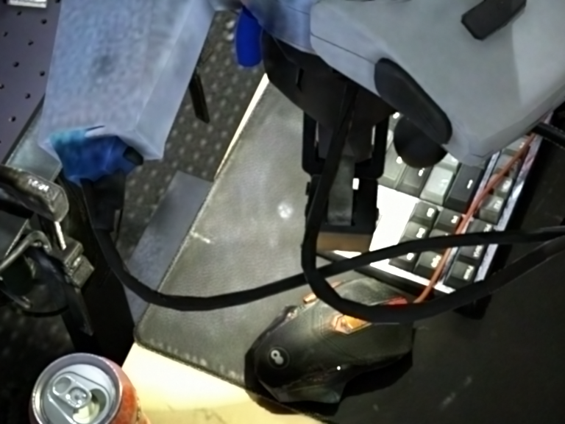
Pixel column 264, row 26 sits 36.5 centimeters from the camera.
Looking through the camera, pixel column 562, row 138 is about 52.9 centimeters away.
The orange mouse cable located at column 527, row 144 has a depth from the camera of 84.2 centimeters.
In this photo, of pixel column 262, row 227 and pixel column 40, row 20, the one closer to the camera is pixel column 262, row 227.
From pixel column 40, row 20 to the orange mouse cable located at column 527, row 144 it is 44.2 centimeters.
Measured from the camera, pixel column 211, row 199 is 87.2 centimeters away.
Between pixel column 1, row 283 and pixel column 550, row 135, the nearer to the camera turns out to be pixel column 550, row 135.
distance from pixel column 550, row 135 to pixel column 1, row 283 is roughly 67.3 centimeters
